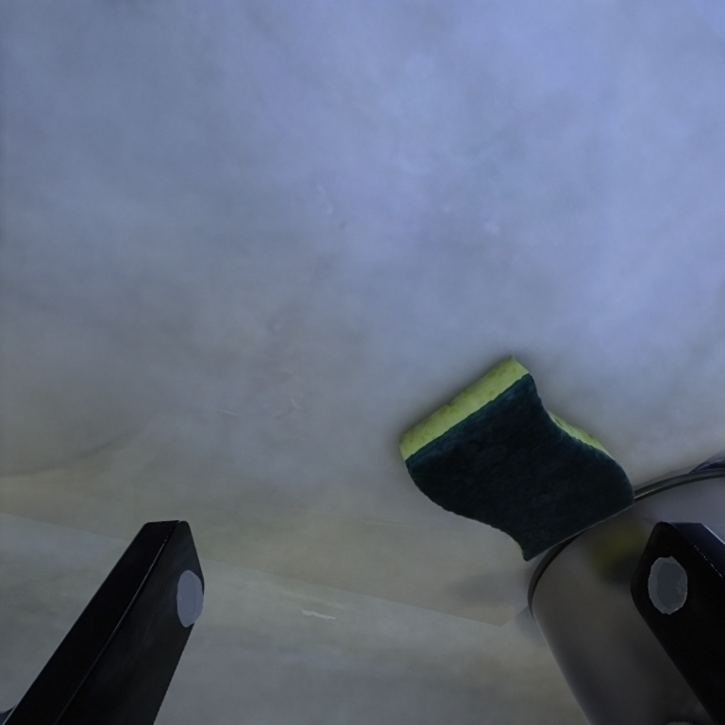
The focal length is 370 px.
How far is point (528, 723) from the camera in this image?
0.928 ft

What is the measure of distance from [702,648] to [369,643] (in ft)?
0.835

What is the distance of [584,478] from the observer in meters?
0.179

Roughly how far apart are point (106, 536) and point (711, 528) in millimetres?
317

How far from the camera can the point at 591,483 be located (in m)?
0.182

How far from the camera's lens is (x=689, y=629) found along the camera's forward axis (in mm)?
60

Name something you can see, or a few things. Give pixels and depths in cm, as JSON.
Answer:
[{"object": "sponge", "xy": [490, 433], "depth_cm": 15.8}]

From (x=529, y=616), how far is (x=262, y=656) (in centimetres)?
20.1

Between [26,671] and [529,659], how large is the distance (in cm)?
34.4

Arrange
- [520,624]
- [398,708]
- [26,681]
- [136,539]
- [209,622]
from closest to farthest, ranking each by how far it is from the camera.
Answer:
[136,539]
[26,681]
[209,622]
[398,708]
[520,624]

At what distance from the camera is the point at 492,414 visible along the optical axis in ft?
0.504

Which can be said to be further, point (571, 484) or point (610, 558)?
point (610, 558)

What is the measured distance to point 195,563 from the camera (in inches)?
2.76

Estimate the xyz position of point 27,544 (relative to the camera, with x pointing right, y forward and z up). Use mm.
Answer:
(-172, 188, -94)

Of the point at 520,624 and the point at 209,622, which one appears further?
the point at 520,624

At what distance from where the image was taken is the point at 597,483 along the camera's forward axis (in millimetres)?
183

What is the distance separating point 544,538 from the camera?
0.200m

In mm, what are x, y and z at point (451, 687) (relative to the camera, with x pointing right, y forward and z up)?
(66, 271, -241)
